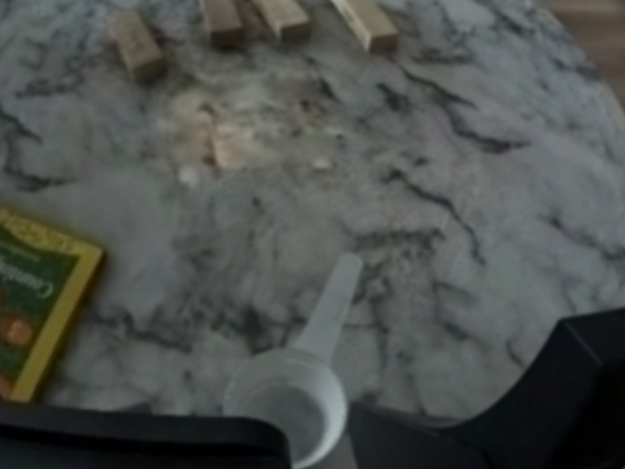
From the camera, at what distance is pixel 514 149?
0.31m

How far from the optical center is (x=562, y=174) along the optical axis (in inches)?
11.83

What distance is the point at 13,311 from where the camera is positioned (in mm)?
219

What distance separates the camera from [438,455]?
88 mm

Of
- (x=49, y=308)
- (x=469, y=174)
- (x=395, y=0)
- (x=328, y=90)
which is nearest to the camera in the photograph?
(x=49, y=308)

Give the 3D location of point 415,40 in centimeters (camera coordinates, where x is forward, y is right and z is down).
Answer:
(35.6, 8.3, -14.9)

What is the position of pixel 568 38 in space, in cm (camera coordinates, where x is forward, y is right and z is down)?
(38.0, 23.7, -16.8)

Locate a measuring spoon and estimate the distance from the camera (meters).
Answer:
(315, 423), 0.217 meters

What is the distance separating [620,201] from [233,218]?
0.845ft

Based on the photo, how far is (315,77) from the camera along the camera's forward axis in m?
0.33

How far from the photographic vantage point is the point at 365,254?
0.26 meters

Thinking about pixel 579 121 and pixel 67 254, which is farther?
pixel 579 121

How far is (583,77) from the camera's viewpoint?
354 mm

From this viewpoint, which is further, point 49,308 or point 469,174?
point 469,174

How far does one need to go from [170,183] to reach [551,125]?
0.27 m

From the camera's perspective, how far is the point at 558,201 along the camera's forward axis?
0.949 ft

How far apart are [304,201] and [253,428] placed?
9.42 inches

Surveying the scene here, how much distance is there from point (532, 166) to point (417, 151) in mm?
81

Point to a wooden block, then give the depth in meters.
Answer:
(123, 36), 0.317 meters
